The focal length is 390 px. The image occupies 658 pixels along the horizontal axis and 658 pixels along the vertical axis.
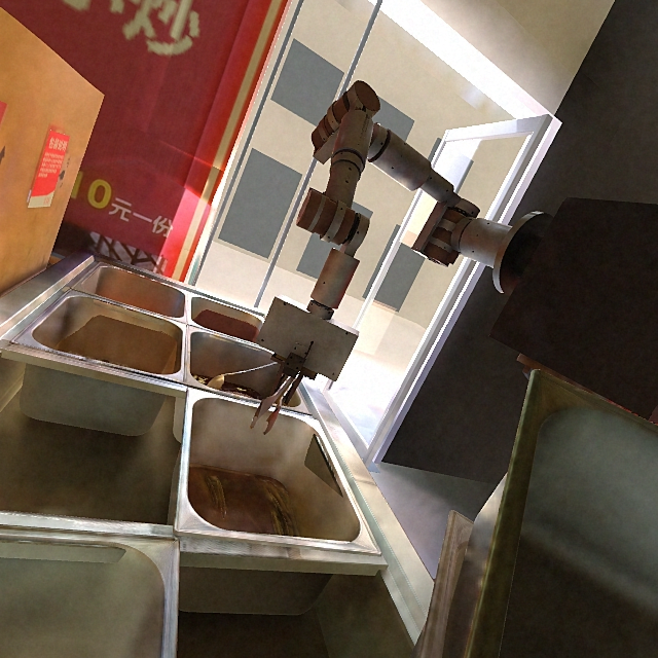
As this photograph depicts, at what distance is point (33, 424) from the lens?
2.211ft

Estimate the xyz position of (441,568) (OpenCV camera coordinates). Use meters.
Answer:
(0.085, 0.181, 0.294)

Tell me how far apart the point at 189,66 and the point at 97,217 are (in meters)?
0.55

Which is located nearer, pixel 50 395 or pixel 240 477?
pixel 50 395

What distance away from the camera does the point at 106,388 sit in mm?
673

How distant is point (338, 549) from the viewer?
478 millimetres

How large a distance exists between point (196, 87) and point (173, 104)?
90 millimetres

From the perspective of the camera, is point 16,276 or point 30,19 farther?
point 30,19

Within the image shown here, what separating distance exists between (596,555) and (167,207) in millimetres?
1375

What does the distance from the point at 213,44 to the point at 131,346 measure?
0.95 metres

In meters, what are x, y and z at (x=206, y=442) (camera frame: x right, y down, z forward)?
(-0.227, 0.210, 0.718)

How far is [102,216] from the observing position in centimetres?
124.7

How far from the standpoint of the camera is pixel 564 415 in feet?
0.93

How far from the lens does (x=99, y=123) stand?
3.795 ft

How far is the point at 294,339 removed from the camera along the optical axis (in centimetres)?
60.9

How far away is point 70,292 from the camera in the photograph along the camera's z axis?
0.86 m

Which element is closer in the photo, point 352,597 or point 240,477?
point 352,597
